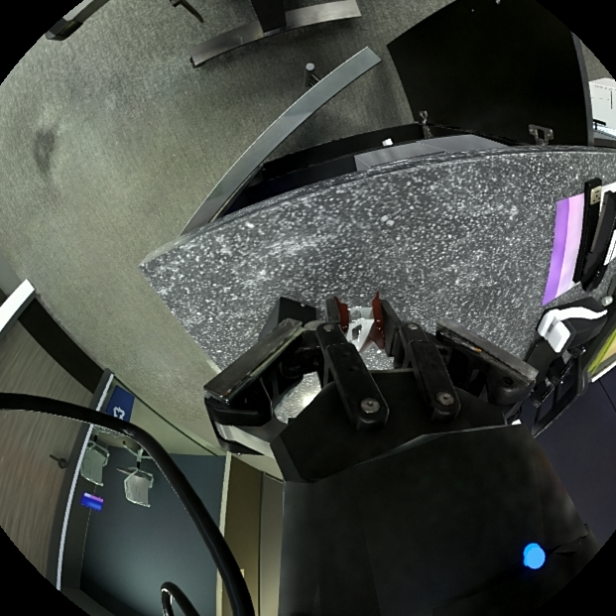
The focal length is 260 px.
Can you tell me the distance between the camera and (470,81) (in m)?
0.326

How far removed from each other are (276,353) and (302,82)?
103.7cm

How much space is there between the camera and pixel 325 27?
0.549 meters

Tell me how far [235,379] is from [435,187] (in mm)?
220

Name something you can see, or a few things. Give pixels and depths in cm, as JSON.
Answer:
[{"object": "black stapler", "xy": [595, 263], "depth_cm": 19.5}, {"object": "cabinet door", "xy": [472, 63], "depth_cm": 28.1}]

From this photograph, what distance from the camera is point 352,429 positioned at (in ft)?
0.236

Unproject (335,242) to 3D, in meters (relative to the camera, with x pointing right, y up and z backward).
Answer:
(0.025, 0.060, -0.233)

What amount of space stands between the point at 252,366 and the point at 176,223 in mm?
1205

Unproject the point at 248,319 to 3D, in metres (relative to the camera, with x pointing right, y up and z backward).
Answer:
(-0.068, -0.014, -0.292)

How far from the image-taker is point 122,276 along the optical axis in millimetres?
1225

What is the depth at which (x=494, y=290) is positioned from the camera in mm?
271

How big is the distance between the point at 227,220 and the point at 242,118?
2.853 feet

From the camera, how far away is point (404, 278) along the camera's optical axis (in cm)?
25.9

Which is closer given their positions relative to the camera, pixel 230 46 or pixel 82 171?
pixel 230 46

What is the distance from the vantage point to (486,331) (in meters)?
0.321

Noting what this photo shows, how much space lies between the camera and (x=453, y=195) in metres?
0.199

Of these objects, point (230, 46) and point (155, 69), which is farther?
point (155, 69)

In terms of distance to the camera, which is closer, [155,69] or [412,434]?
[412,434]
